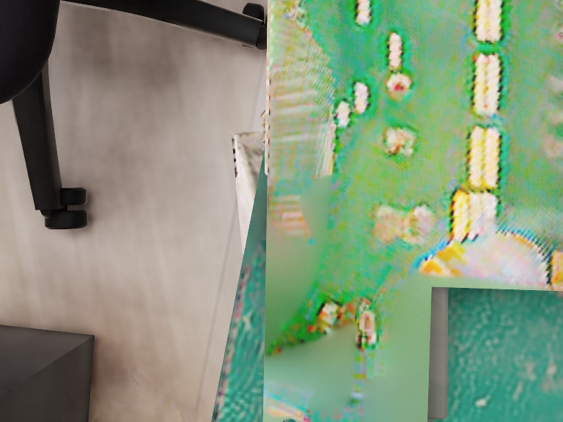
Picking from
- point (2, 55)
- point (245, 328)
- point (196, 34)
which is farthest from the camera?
point (196, 34)

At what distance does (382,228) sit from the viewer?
13.3 cm

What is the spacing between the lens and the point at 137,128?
0.933 m

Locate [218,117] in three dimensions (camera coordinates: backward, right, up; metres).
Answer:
(-0.923, -0.075, 0.112)

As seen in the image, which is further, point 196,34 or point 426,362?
point 196,34

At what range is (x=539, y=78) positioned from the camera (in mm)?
129

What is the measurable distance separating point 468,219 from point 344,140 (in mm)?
25

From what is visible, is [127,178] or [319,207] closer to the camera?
[319,207]

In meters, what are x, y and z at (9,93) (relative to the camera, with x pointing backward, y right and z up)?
(-0.499, -0.176, 0.076)

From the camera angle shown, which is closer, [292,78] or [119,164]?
[292,78]

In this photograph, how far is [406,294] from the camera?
0.133 m

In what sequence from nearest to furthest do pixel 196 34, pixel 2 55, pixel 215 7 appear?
pixel 2 55 → pixel 215 7 → pixel 196 34

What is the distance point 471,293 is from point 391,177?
5.0cm

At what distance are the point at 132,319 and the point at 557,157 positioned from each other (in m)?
0.860

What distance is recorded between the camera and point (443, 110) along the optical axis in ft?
0.430

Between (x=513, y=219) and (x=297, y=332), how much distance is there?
0.042 m

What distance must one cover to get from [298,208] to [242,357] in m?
0.055

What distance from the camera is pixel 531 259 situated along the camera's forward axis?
0.131 metres

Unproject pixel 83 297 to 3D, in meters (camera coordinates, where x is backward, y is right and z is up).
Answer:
(-0.951, -0.243, -0.106)

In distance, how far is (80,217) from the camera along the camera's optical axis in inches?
35.70

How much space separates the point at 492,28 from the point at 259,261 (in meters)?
0.073

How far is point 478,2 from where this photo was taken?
5.10 inches

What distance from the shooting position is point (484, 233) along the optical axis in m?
0.132
